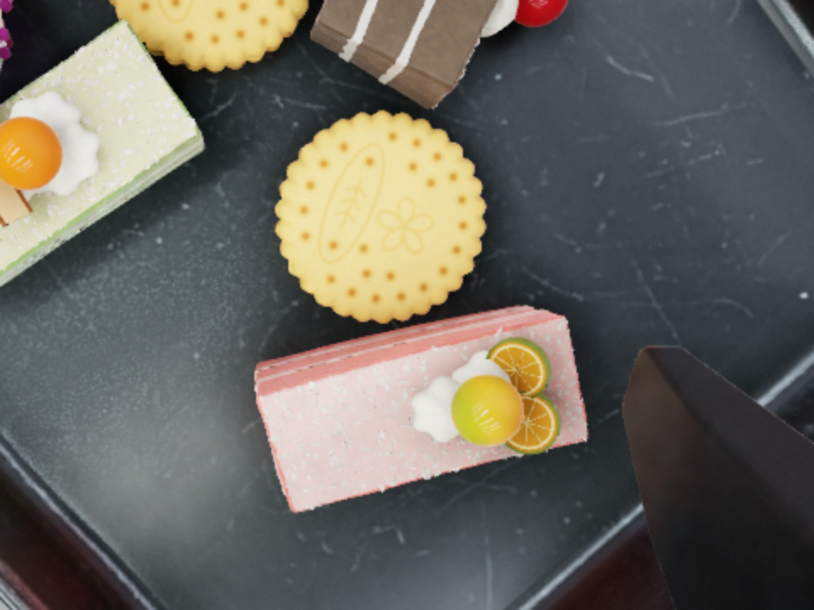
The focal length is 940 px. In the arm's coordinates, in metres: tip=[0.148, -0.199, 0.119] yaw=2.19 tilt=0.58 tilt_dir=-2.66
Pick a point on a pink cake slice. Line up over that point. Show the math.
Pink cake slice: pixel (397, 388)
Where the gripper would land: (219, 302)
Error right in the picture ≈ 0.035 m
Error up in the picture ≈ -0.016 m
Picture right, in the arm's axes = (cos(yaw), sin(yaw)) = (cos(2.19), sin(2.19)) = (-0.580, 0.814)
Picture up, in the arm's axes = (-sin(yaw), cos(yaw)) = (-0.814, -0.580)
Move = error right × picture right + error up × picture up = 0.035 × (-0.580, 0.814) + (-0.016) × (-0.814, -0.580) = (-0.007, 0.038) m
Target = tip + move = (0.148, -0.199) + (-0.007, 0.038) = (0.141, -0.161) m
Distance to move = √((-0.007)² + 0.038²) = 0.039 m
Lined up before the move (within 0.02 m)? 0.039 ≥ 0.02, so no
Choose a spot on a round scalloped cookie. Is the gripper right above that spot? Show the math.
Round scalloped cookie: pixel (348, 200)
Where the gripper would land: (219, 302)
Error right in the picture ≈ 0.028 m
Error up in the picture ≈ 0.023 m
Picture right, in the arm's axes = (cos(yaw), sin(yaw)) = (cos(2.19), sin(2.19)) = (-0.580, 0.814)
Picture up, in the arm's axes = (-sin(yaw), cos(yaw)) = (-0.814, -0.580)
Move = error right × picture right + error up × picture up = 0.028 × (-0.580, 0.814) + 0.023 × (-0.814, -0.580) = (-0.035, 0.009) m
Target = tip + move = (0.148, -0.199) + (-0.035, 0.009) = (0.113, -0.190) m
Distance to move = √((-0.035)² + 0.009²) = 0.036 m
Lined up (within 0.02 m)? 0.036 ≥ 0.02, so no
